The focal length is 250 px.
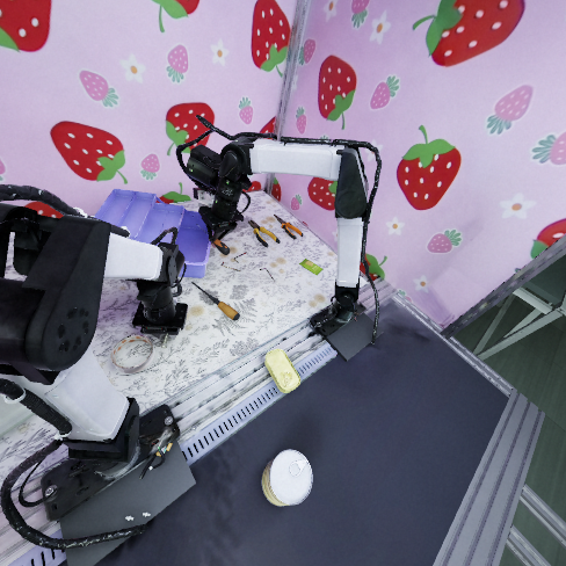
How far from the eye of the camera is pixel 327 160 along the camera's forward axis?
1.523 feet

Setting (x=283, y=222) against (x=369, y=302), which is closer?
(x=369, y=302)

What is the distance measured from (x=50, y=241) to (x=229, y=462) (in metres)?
0.475

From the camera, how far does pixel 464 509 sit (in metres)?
0.516

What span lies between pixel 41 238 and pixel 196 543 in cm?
49.4

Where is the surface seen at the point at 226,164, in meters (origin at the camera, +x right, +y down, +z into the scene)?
(-0.113, -0.236, 0.495)

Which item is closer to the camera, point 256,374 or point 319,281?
point 256,374

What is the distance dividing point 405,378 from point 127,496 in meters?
0.664

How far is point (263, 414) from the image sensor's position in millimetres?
540

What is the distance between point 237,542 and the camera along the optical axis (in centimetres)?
40.0

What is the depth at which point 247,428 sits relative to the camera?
515mm

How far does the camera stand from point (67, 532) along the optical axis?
0.359 m

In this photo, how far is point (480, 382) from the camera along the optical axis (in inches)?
28.87

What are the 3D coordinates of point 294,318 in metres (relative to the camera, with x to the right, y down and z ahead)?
(0.032, 0.106, 0.742)

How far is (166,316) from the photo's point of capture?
511 mm

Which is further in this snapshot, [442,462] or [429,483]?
[442,462]

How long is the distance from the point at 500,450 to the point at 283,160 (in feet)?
2.786
